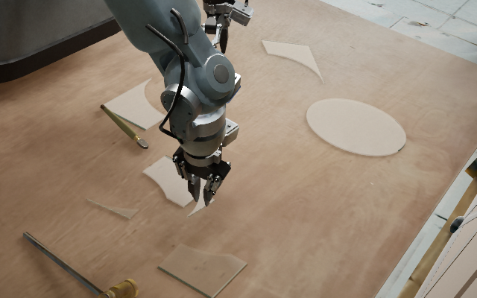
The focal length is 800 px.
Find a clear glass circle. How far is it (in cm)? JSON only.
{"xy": [348, 121], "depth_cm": 175.5}
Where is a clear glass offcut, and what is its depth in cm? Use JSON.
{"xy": [199, 277], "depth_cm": 125.2}
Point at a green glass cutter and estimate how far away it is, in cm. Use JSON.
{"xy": [115, 118], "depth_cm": 156.6}
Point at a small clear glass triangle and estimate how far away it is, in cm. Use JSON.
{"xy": [200, 204], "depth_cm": 134.1}
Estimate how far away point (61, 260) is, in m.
1.209
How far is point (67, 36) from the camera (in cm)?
162.0
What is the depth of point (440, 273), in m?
1.099
